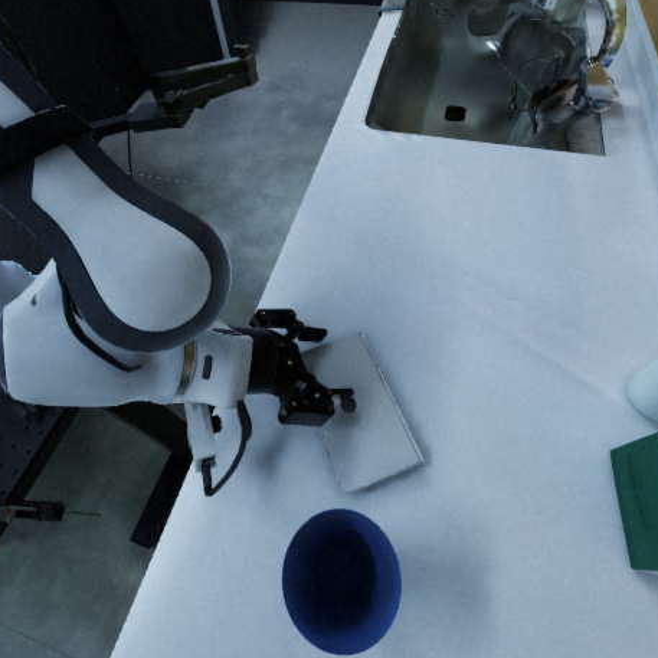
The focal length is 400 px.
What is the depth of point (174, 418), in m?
1.15
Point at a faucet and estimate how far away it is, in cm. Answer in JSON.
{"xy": [589, 87], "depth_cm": 72.3}
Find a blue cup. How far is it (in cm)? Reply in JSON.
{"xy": [333, 582], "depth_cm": 40.4}
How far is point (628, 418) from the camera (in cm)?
47.6
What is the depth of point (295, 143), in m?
2.19
